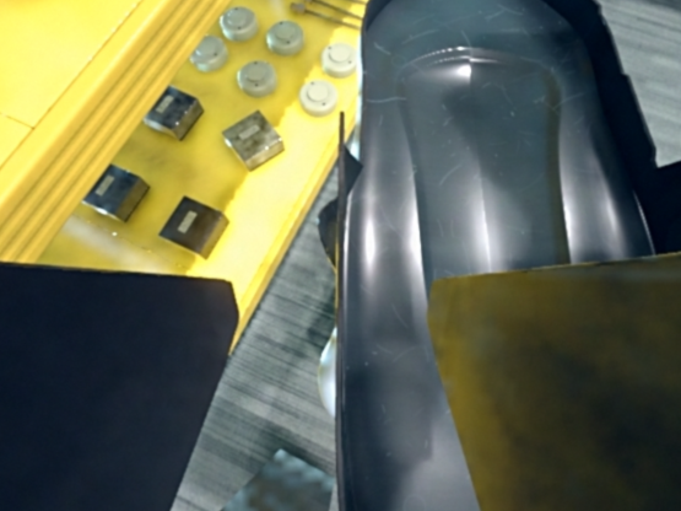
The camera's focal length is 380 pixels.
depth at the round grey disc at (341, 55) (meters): 0.918
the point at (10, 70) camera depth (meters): 0.277
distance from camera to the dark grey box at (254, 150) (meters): 0.830
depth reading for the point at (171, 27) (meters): 0.308
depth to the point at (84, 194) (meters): 0.298
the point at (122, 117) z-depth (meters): 0.301
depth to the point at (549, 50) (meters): 0.205
